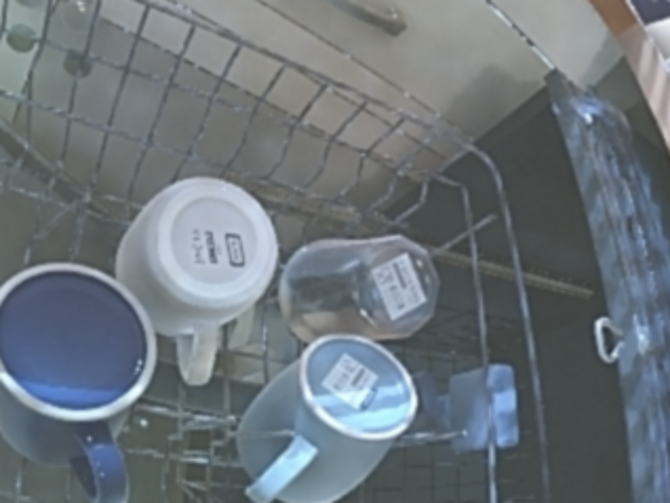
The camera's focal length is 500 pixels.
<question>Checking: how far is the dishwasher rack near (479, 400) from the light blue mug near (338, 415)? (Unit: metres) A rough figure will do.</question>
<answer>0.14 m</answer>
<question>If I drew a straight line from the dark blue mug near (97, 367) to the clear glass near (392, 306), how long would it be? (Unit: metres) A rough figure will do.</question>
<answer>0.17 m</answer>
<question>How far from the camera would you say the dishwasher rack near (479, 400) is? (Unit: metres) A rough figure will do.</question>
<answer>0.35 m</answer>
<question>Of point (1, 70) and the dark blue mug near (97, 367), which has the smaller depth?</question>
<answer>the dark blue mug near (97, 367)</answer>
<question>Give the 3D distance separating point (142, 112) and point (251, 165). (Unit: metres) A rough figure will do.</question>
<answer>0.14 m</answer>
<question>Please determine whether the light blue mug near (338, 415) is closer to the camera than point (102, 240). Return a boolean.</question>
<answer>true</answer>
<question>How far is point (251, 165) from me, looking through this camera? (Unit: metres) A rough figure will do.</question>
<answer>0.56 m</answer>
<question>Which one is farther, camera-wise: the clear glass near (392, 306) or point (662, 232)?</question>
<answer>point (662, 232)</answer>
